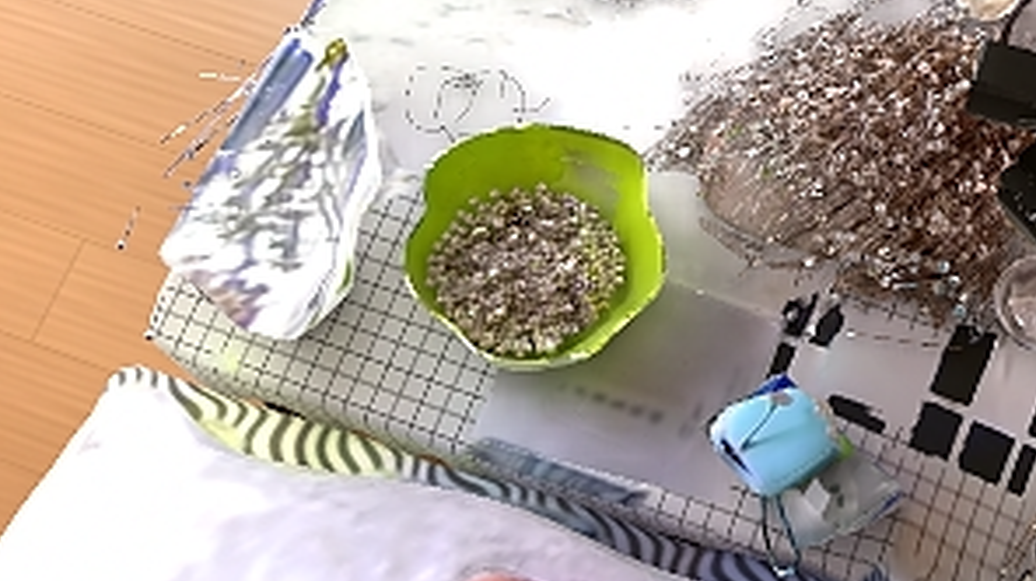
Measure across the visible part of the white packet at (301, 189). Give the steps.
Actual span: about 14.4 cm
Edge pixels: (222, 143), (359, 224)
Span in pixels = sqrt((359 - 222)^2 + (224 - 143)^2) = 159 px
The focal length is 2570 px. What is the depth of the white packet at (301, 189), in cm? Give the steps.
Distance from the camera = focal length * actual span / span in pixels = 2570 * 14.4 / 159 = 232.8 cm
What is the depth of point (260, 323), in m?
2.237
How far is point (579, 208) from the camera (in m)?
2.320
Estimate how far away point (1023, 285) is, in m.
2.259
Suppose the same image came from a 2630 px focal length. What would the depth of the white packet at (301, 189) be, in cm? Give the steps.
Distance from the camera = focal length * actual span / span in pixels = 2630 * 14.4 / 159 = 238.2 cm
